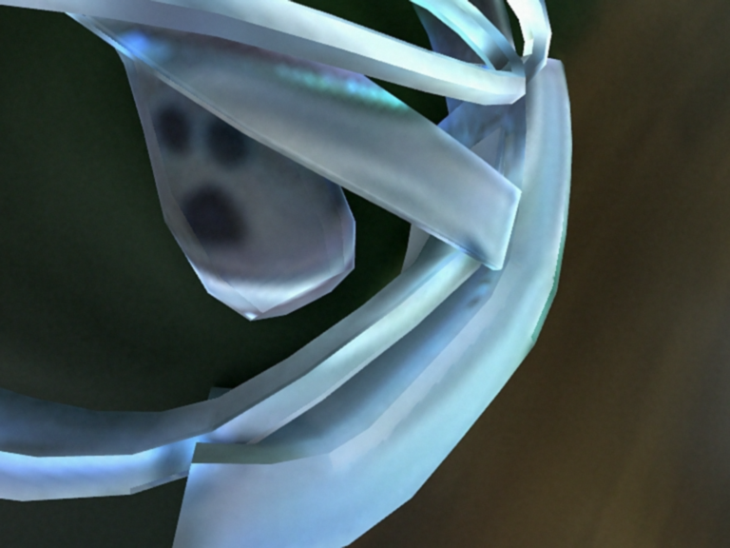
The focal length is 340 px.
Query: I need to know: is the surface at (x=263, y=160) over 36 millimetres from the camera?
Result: Yep
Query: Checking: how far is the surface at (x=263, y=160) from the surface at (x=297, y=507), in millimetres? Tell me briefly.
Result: Going straight from the surface at (x=263, y=160) to the surface at (x=297, y=507) covers 77 millimetres.
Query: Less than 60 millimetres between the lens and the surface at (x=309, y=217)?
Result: Nope
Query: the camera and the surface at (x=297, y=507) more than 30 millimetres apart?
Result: Yep
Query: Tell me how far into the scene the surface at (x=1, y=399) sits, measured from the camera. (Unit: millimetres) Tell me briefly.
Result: Measured from the camera, the surface at (x=1, y=399) is 73 millimetres away.
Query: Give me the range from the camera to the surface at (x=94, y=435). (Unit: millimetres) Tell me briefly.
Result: In this image, the depth of the surface at (x=94, y=435) is roughly 69 millimetres.
